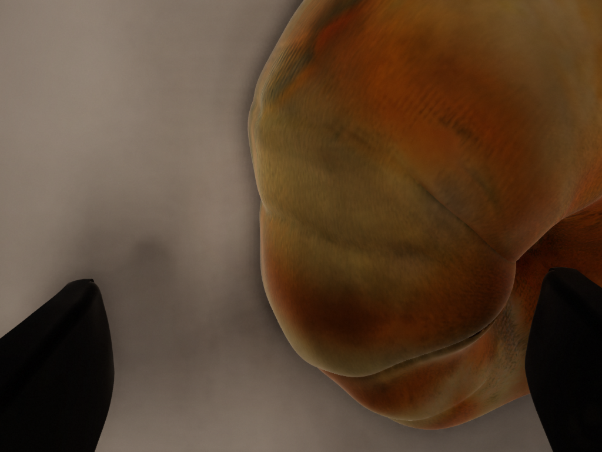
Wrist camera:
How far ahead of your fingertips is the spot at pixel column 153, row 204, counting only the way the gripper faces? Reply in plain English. About 36 mm.
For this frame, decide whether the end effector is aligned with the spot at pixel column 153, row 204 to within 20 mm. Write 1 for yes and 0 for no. 0
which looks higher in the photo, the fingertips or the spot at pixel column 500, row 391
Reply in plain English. In the photo, the fingertips appear higher than the spot at pixel column 500, row 391.
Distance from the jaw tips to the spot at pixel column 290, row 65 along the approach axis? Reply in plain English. 19 mm ahead.
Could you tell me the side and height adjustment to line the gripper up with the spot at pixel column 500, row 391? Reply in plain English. Go 41 mm right and 36 mm down.
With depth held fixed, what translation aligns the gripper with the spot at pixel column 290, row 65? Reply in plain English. Jog 5 mm left and 39 mm up.
